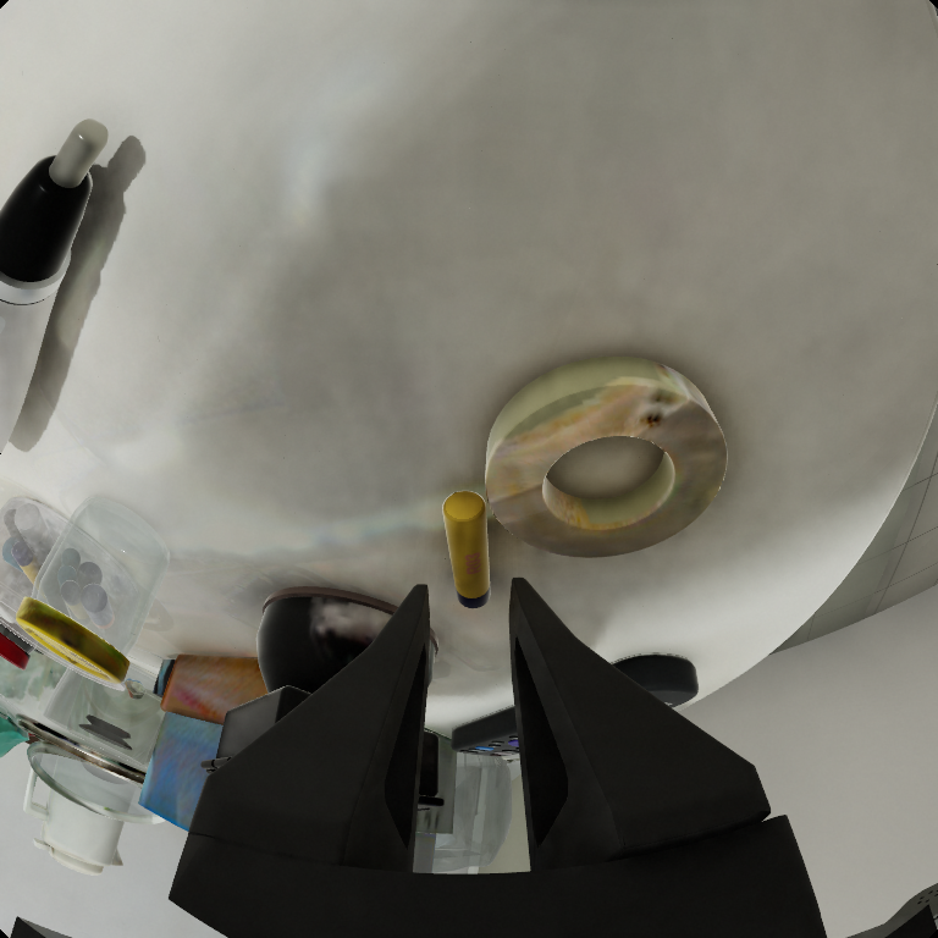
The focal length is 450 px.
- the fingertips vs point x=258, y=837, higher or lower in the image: higher
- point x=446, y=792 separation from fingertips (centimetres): 27
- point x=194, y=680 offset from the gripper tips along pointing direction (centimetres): 5
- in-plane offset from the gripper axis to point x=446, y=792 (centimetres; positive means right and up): -2, -26
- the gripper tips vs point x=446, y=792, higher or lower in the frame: higher
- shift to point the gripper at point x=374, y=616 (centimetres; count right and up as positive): -3, -3
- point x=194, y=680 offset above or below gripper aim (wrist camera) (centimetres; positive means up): -13
